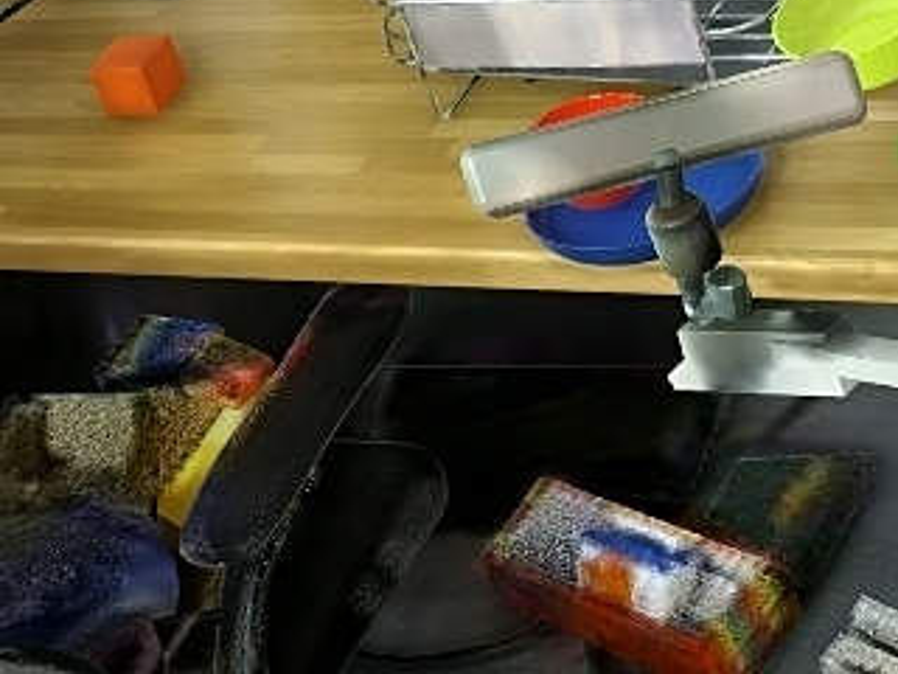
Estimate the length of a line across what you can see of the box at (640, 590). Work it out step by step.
Real span ≈ 13.7 cm
Edge pixels: (616, 654), (667, 522)
Span in pixels = sqrt((667 - 616)^2 + (654 - 522)^2) = 142 px
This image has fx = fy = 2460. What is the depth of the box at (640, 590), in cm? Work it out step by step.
Depth = focal length * real span / span in pixels = 2460 * 13.7 / 142 = 237.3 cm
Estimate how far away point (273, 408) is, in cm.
189.6
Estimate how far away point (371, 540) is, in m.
2.059
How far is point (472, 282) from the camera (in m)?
1.852
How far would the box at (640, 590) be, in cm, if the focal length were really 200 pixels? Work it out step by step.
Depth = focal length * real span / span in pixels = 200 * 13.7 / 142 = 19.3 cm
